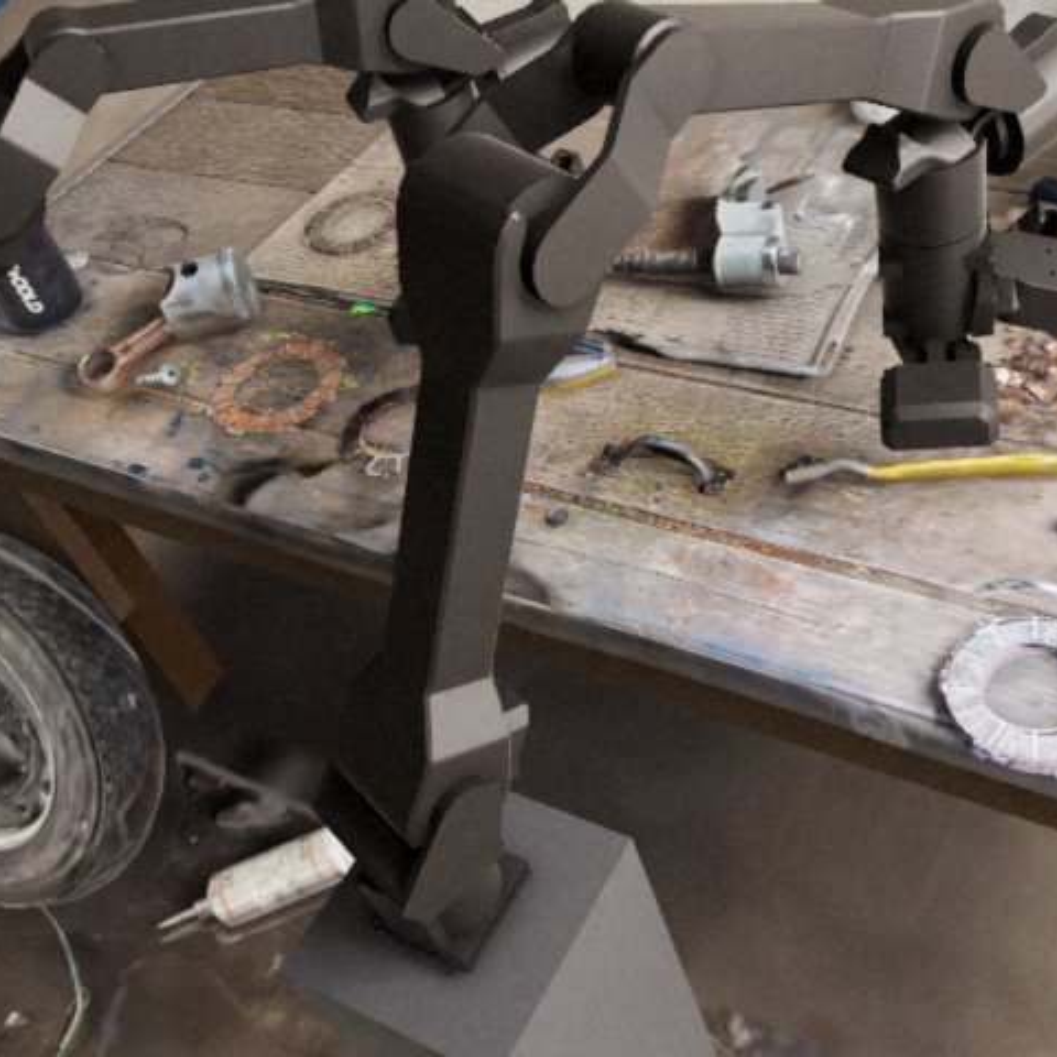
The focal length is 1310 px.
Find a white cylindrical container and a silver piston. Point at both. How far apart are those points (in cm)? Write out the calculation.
White cylindrical container: at (282, 881), depth ≈ 133.3 cm
Silver piston: at (201, 307), depth ≈ 107.2 cm
Offset across the image ≈ 54.2 cm
Depth offset = 133.3 − 107.2 = 26.1 cm
Straight-line distance = √(offset across the image² + depth offset²) = √(54.2² + 26.1²) = 60.2 cm
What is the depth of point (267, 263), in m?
1.157
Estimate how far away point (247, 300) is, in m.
1.086
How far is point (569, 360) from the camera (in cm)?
96.5
